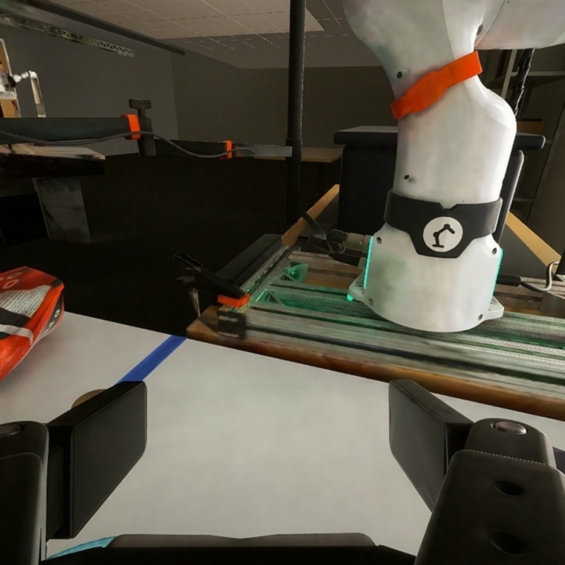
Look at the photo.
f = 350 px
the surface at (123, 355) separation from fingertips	37.0 cm
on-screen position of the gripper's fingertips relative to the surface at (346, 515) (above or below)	above
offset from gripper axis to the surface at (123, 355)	19.0 cm left, 4.5 cm down
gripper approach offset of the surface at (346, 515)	14.7 cm
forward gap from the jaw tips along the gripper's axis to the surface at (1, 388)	25.9 cm
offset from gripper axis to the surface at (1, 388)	29.4 cm left, 6.9 cm down
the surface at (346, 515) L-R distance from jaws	5.2 cm right
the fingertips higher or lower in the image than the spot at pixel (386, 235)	lower
